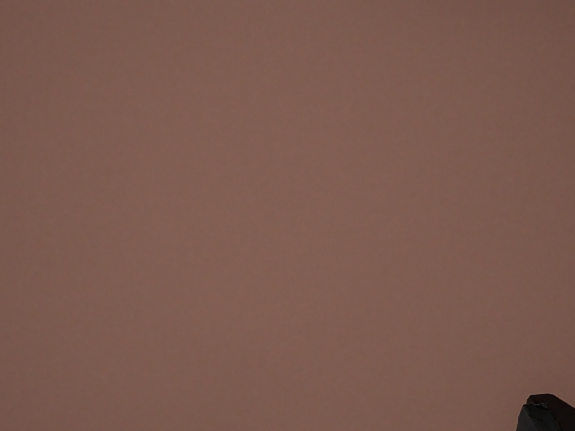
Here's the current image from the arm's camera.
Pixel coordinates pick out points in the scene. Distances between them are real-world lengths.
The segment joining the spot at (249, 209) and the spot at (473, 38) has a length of 4.9 cm.
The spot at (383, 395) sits 14.7 cm from the camera.
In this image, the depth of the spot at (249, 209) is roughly 15.3 cm.
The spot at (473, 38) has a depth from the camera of 15.3 cm.
